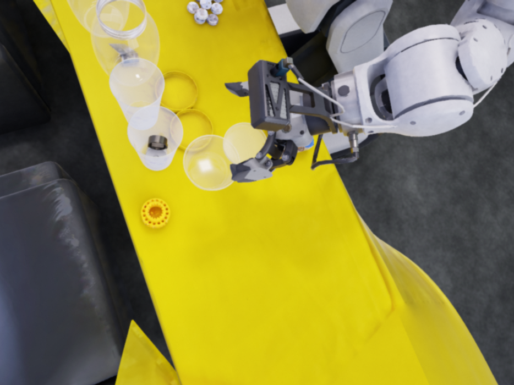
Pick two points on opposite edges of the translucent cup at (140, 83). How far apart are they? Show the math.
Actual size ≈ 9.2 cm
Edge pixels: (115, 97), (161, 72)
Apparent size = √((161 - 115)² + (97 - 72)²) = 52 px
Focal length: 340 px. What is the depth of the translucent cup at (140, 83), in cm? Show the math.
Depth = focal length × actual size / apparent size = 340 × 9.2 / 52 = 60.2 cm
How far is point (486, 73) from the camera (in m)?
0.339
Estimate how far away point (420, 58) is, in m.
0.353
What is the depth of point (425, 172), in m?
1.668
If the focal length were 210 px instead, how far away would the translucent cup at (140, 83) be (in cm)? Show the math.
Depth = focal length × actual size / apparent size = 210 × 9.2 / 52 = 37.2 cm
